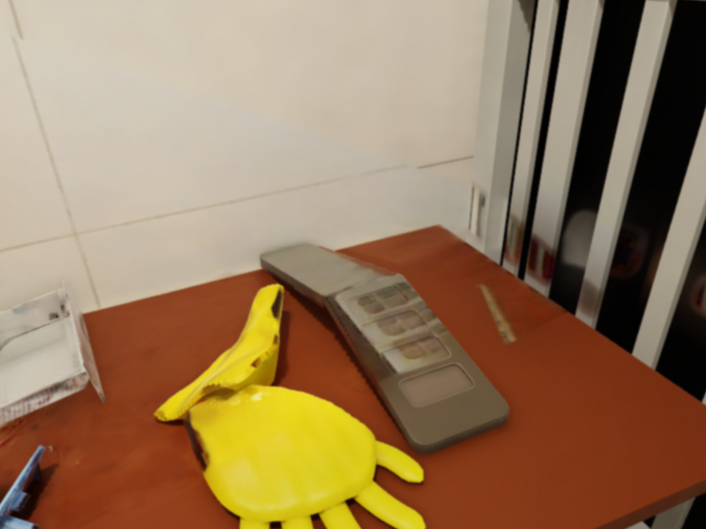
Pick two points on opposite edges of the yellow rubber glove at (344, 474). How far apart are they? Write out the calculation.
True size ≈ 15.2 cm
Edge pixels: (238, 515), (404, 452)
Apparent size = sqrt((404 - 238)^2 + (515 - 452)^2) = 178 px
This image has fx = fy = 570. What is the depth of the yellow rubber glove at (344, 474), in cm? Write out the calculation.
Distance = focal length * true size / apparent size = 570 * 15.2 / 178 = 48.7 cm
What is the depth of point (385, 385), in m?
0.548
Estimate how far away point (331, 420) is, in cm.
51.4
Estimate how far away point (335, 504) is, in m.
0.461
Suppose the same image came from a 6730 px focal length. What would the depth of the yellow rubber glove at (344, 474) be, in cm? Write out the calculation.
Distance = focal length * true size / apparent size = 6730 * 15.2 / 178 = 574.7 cm
